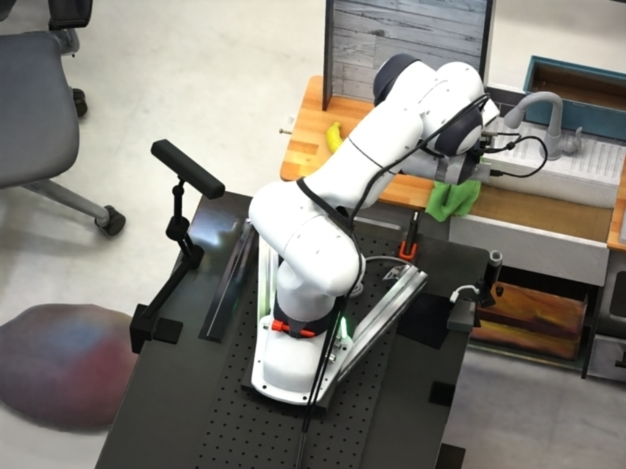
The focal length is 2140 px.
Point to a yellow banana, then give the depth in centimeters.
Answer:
[335,144], 463.1 centimeters

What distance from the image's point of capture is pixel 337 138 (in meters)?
4.638

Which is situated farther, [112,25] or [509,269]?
[112,25]

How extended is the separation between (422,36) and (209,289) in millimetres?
731

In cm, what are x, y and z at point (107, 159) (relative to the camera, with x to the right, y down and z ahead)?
(-51.6, -19.0, 536.9)

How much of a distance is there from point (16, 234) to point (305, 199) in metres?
1.612

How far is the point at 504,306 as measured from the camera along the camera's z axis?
482.0 cm

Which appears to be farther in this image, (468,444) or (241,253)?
(468,444)

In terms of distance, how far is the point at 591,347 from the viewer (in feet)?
16.009

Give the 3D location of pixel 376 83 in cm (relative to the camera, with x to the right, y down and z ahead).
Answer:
(11.4, -27.2, 384.3)

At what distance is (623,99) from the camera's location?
4.606 meters

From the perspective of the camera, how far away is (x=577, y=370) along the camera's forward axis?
501.4 cm

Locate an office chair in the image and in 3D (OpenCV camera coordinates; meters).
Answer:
[33,138], at (-0.623, -0.214, 4.768)

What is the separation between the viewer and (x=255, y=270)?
4268mm

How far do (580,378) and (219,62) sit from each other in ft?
4.227

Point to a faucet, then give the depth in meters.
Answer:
(516, 115), 4.510 meters

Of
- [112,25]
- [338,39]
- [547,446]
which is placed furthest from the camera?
[112,25]

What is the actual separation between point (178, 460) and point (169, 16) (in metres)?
1.886

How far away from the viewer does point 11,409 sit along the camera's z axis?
4962mm

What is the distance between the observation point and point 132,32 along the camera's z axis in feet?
18.376
